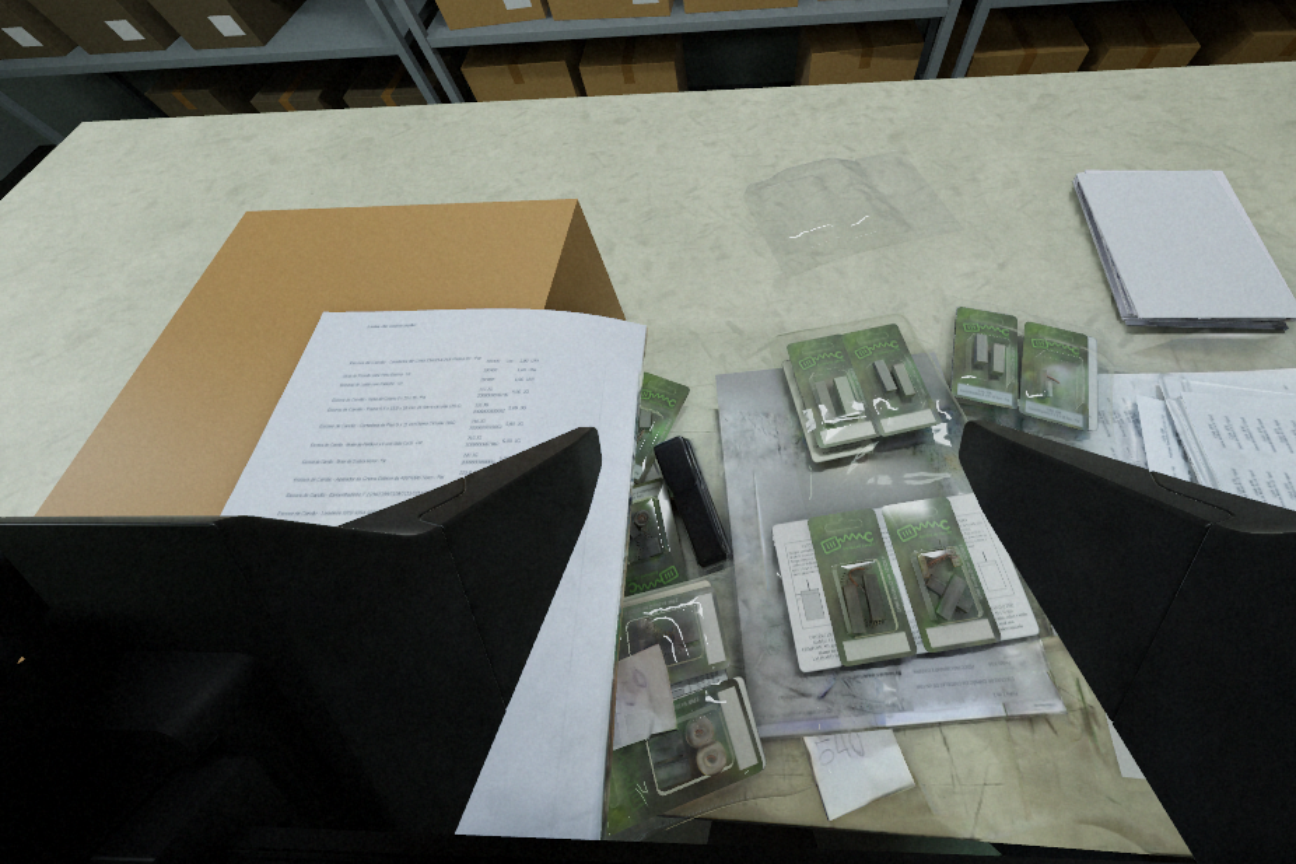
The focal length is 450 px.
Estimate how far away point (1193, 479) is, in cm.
36.5
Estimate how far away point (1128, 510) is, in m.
0.064
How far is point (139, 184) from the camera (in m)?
0.654
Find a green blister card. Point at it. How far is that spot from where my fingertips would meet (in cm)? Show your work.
Where the fingertips would meet: pixel (778, 446), depth ≈ 10.9 cm
Green blister card: pixel (875, 639), depth ≈ 32.2 cm
Forward = object depth - fingertip depth = 32.2 - 10.9 = 21.3 cm
Right of the fingertips ≈ 9.9 cm
Down from the fingertips ≈ 15.4 cm
Straight-line distance = √(forward² + right² + down²) = √(21.3² + 9.9² + 15.4²) = 28.1 cm
